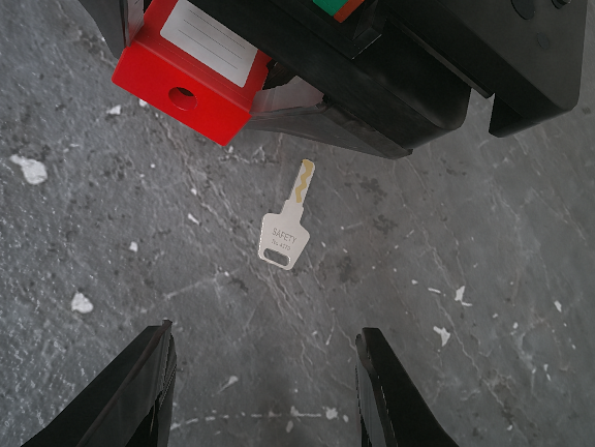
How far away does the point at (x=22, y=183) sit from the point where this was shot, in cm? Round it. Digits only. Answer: 17
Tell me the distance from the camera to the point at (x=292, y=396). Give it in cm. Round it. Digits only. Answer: 20
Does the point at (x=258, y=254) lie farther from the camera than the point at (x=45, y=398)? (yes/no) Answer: yes
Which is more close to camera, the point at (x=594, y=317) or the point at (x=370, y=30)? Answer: point at (x=370, y=30)
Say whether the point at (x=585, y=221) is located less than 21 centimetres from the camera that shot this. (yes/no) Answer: no
